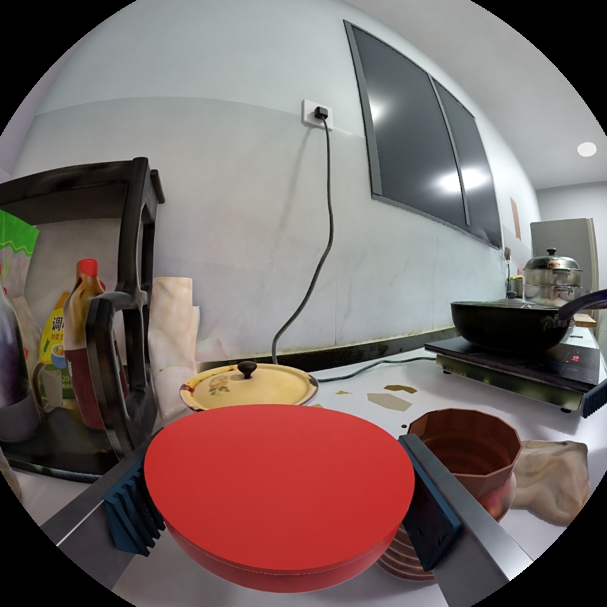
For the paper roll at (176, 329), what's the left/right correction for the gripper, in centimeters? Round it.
left 18 cm

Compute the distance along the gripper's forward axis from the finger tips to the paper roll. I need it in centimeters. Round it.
26 cm

